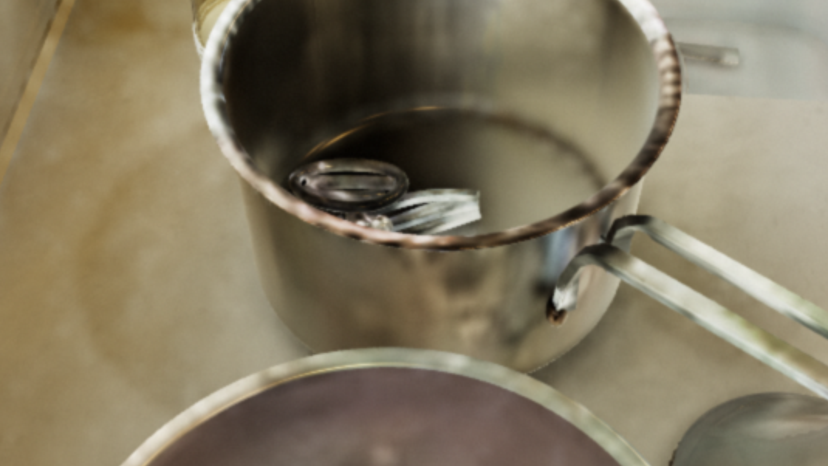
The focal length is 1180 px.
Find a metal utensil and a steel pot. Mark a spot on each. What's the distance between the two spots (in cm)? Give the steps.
Metal utensil: pixel (444, 208), depth ≈ 50.6 cm
Steel pot: pixel (429, 28), depth ≈ 51.8 cm
Difference across the image ≈ 8.0 cm
Depth difference = 51.8 − 50.6 = 1.2 cm
Distance = √(difference across the image² + depth difference²) = √(8.0² + 1.2²) = 8.1 cm
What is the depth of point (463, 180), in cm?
53.2
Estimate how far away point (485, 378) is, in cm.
38.5
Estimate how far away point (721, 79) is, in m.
0.899
